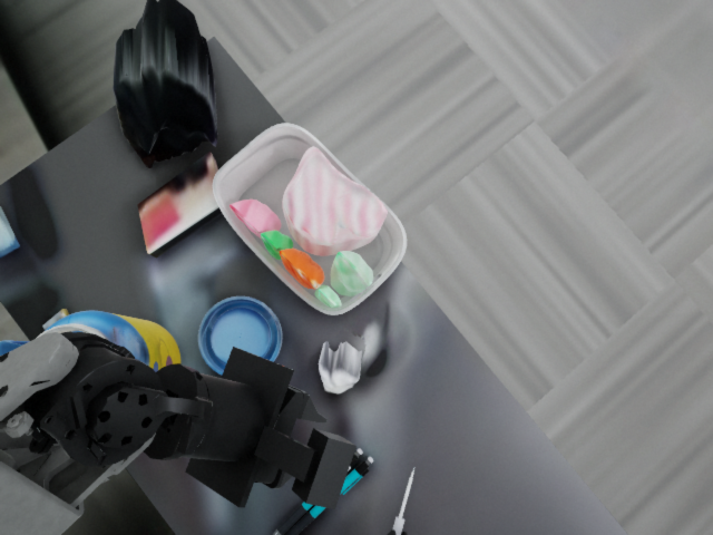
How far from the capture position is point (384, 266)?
65.0 cm

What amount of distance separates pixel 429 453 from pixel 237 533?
23.2 cm

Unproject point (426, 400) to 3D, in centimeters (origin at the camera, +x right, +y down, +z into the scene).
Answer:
(8.1, 15.6, 66.3)

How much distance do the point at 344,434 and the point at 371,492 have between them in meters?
0.071

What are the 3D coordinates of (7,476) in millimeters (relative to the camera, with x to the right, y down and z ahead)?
(-181, 108, 294)

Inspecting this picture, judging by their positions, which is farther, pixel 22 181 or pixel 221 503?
pixel 22 181

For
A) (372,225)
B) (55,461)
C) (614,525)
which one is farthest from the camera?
(614,525)

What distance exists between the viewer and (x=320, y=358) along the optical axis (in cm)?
65.1

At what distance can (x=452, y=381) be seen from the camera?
2.192 feet

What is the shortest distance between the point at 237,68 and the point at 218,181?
0.177 meters

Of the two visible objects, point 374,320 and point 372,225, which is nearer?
point 372,225

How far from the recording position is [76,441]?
304 mm

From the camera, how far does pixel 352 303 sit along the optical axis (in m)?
0.610

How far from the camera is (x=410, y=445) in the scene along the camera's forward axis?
654mm

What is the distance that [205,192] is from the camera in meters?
0.651

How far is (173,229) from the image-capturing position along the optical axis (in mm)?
642

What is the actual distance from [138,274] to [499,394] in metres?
0.448
